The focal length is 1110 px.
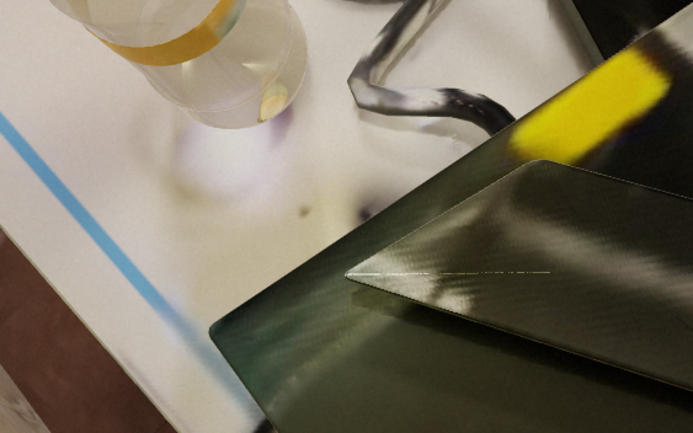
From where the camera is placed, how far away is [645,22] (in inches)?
18.90

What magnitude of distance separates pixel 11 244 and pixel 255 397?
1161 mm

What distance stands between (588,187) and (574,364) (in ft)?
0.187

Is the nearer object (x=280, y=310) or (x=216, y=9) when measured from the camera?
(x=280, y=310)

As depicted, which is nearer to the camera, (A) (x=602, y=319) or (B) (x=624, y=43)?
(A) (x=602, y=319)

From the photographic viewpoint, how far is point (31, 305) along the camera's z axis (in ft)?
4.732

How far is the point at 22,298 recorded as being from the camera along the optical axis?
1447 mm

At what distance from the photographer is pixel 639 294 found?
0.344 metres

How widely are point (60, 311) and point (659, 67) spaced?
3.854ft

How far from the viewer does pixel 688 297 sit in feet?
1.118

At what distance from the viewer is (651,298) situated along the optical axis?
1.124 feet

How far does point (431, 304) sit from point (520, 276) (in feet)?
0.096

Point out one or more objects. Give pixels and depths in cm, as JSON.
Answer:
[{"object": "clear plastic water bottle", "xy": [219, 64], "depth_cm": 47.0}]

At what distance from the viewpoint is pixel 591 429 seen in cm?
35.5

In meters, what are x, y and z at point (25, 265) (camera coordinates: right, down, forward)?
(-0.424, 0.064, 1.455)

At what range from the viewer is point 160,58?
0.446 meters

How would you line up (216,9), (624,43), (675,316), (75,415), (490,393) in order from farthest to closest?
(75,415) > (624,43) > (216,9) > (490,393) > (675,316)

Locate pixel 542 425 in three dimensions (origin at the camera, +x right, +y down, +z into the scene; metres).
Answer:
(0.063, 0.067, 0.358)
